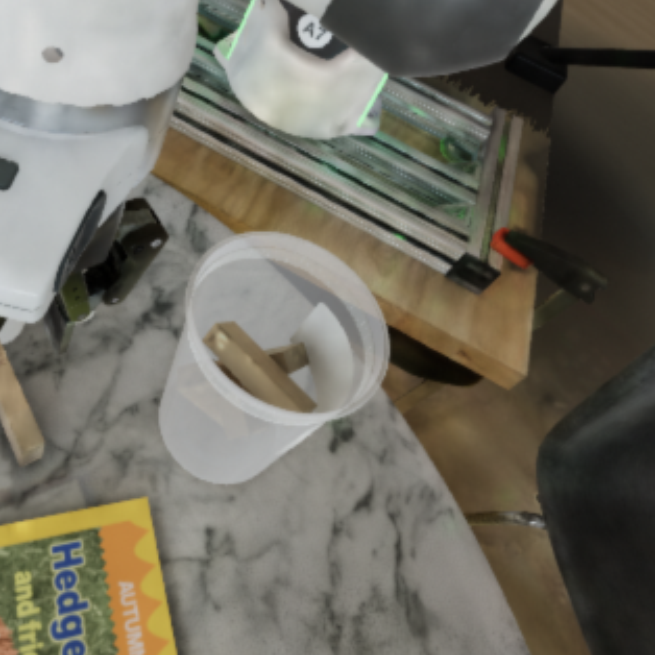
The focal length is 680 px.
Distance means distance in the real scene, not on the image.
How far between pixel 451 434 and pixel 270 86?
1058mm

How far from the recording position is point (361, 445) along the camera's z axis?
517 millimetres

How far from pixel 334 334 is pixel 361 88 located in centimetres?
29.8

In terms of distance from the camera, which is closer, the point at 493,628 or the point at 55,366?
the point at 55,366

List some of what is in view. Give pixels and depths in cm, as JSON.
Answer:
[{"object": "clear plastic container", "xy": [228, 439], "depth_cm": 39.0}, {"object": "wooden block", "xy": [28, 449], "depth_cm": 38.8}]

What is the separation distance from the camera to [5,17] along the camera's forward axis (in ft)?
0.504

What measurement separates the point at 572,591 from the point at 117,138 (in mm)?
856

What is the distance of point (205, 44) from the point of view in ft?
2.221

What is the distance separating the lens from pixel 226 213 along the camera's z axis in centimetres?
62.2

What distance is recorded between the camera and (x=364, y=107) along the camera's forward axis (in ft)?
2.123

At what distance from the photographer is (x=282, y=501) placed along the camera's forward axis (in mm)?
470

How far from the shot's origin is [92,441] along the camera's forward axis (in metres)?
0.433

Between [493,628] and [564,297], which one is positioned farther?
[564,297]

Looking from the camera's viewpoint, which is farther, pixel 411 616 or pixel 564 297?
pixel 564 297

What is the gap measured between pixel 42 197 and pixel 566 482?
877 mm

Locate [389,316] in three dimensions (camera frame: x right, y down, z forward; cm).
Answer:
(5.4, -1.5, 66.3)

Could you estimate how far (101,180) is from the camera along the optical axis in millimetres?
186

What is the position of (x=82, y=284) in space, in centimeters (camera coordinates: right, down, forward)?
(-11.7, -2.0, 31.2)
